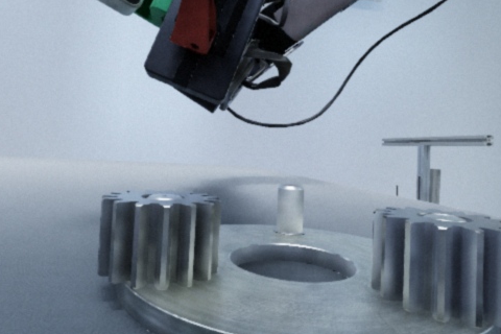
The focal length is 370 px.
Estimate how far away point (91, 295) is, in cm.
12.5
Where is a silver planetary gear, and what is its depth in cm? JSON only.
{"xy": [168, 236], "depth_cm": 11.3}
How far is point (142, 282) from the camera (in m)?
0.11
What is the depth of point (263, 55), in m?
0.28
